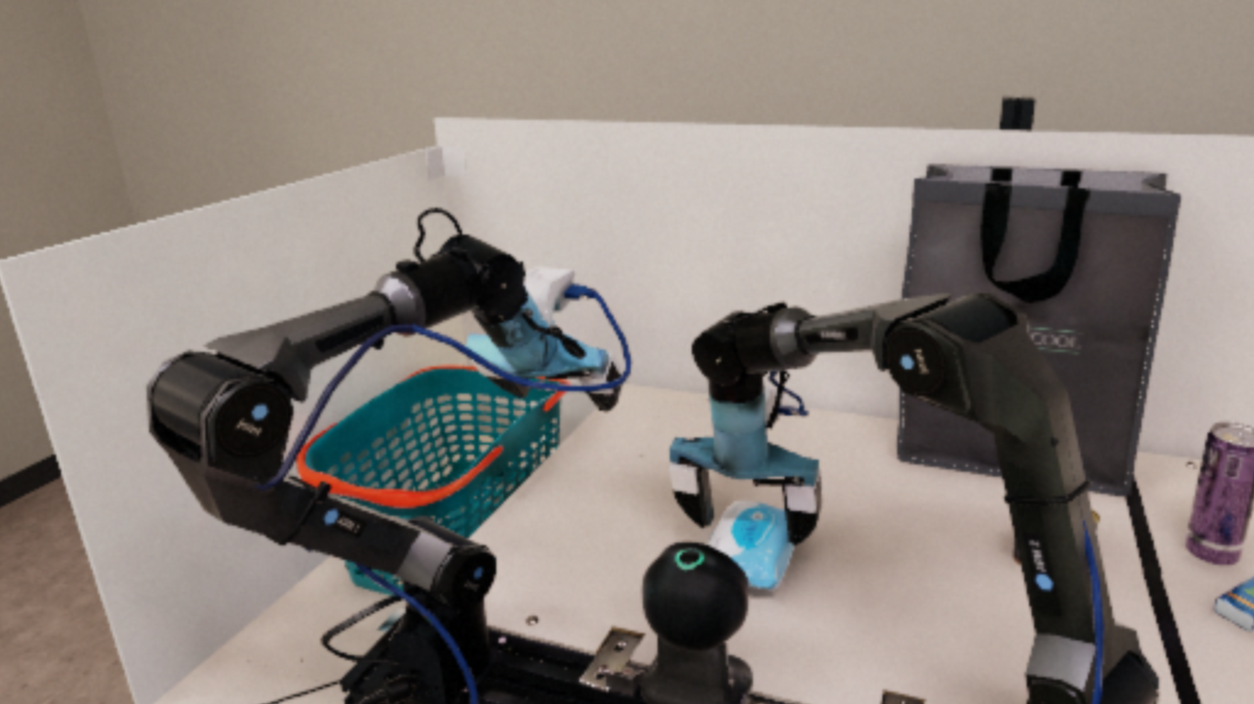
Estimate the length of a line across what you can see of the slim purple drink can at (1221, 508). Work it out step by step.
Physical size ≈ 16.5 cm
Endpoints: (1208, 564), (1242, 423)
Size in the image = √((1242 - 1208)² + (564 - 423)²) = 145 px
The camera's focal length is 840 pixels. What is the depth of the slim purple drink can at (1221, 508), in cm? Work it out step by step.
Depth = focal length × physical size / size in the image = 840 × 16.5 / 145 = 95.6 cm
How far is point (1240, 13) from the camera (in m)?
1.678
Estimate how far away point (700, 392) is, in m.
1.399
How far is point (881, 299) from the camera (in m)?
1.241
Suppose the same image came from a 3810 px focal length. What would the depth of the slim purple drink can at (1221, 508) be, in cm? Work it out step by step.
Depth = focal length × physical size / size in the image = 3810 × 16.5 / 145 = 433.6 cm
